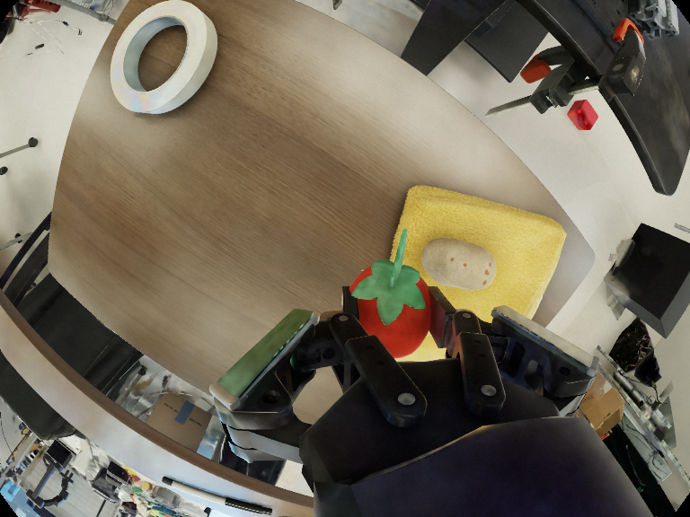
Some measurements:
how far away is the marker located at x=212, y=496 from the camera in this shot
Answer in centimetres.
21.9 cm.

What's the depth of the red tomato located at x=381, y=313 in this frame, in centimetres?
14.1 cm.

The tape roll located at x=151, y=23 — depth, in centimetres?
15.9 cm.

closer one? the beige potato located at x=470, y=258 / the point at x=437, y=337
The point at x=437, y=337.

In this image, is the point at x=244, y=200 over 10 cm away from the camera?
Yes.

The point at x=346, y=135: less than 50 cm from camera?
Yes.

